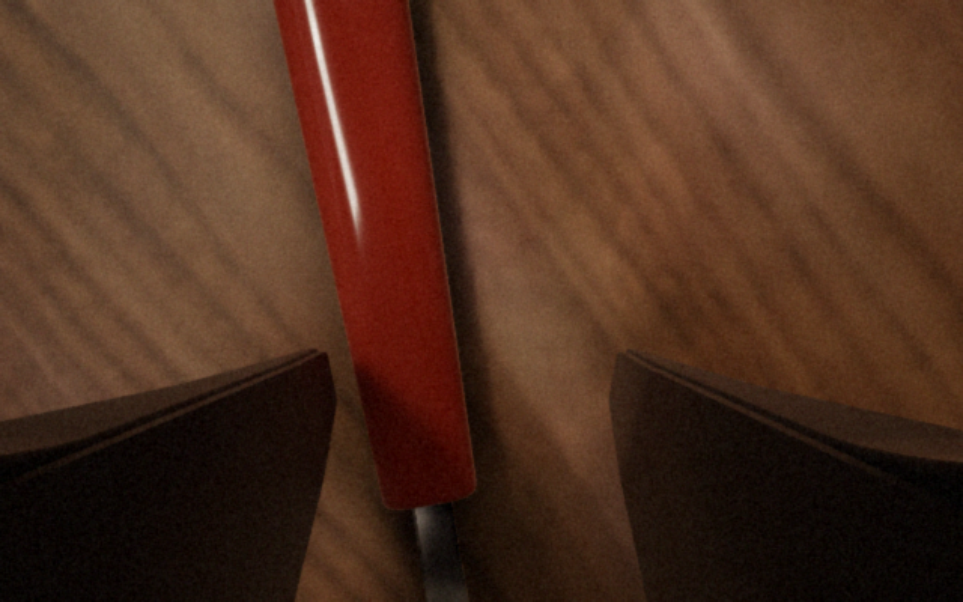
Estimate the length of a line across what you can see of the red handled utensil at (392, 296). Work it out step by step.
Actual size ≈ 1.7 cm
Opposite edges: (340, 307), (448, 285)
Size in pixels = √((448 - 340)² + (307 - 285)²) = 110 px
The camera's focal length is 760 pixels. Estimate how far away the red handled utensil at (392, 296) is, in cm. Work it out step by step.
Distance = focal length × actual size / size in pixels = 760 × 1.7 / 110 = 11.7 cm
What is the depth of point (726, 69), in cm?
12.6
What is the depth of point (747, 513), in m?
0.060
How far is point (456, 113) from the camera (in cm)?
12.5
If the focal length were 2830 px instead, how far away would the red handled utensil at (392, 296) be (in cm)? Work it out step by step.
Distance = focal length × actual size / size in pixels = 2830 × 1.7 / 110 = 43.7 cm
